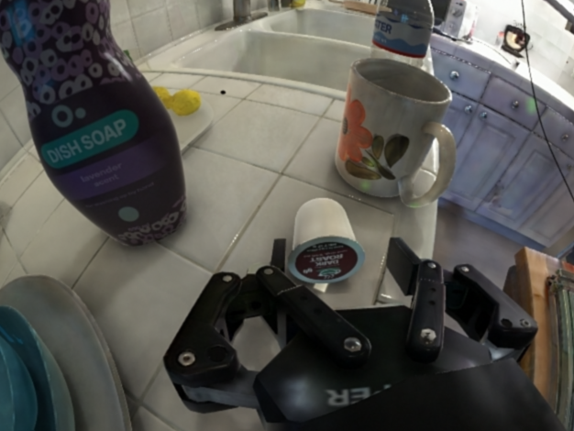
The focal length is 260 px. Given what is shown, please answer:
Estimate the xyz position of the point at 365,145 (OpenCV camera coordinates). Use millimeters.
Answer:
(61, -54, 190)

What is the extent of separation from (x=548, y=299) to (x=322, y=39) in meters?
0.781

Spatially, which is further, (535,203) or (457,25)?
(535,203)

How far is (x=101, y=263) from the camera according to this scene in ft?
0.597

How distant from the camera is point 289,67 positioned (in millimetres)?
688

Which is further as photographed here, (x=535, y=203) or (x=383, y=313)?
(x=535, y=203)

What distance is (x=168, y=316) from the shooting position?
0.161m

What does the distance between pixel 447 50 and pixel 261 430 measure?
116.6cm

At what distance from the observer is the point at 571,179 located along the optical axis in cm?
73.2

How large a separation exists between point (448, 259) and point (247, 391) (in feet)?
4.677

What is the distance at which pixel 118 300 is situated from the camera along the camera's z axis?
0.165 metres

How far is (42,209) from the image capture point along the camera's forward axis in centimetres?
21.7

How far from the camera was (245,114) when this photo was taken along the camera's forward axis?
30.4cm

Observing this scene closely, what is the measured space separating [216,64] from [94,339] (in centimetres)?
66.0

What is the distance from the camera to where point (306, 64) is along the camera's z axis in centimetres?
66.1

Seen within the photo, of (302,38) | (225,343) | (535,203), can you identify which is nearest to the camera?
(225,343)

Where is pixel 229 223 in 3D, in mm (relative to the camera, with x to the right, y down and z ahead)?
(-47, 6, 208)

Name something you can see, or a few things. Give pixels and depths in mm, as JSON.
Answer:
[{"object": "base cabinet door", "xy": [498, 150], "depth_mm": 917}, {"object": "white mug", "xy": [383, 151], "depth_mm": 184}, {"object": "purple soap bottle", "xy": [131, 176], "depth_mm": 142}, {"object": "clear water bottle", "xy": [405, 7], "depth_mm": 172}, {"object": "coffee pod", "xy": [316, 251], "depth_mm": 152}]
